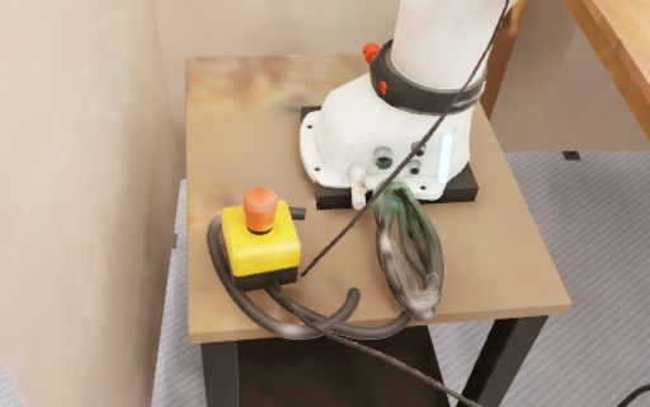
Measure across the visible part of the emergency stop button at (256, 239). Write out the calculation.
Actual size: about 7.8 cm
Edges: (224, 247), (295, 230)
Size in pixels = sqrt((295 - 224)^2 + (247 - 230)^2) = 73 px
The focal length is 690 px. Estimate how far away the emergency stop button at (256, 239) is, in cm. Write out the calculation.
Distance from the camera = focal length * actual size / size in pixels = 690 * 7.8 / 73 = 73.7 cm
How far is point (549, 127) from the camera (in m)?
1.742
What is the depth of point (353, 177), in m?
0.832
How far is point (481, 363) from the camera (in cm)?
94.2
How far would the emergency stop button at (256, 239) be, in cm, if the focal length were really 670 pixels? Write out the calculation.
Distance from the camera = focal length * actual size / size in pixels = 670 * 7.8 / 73 = 71.6 cm
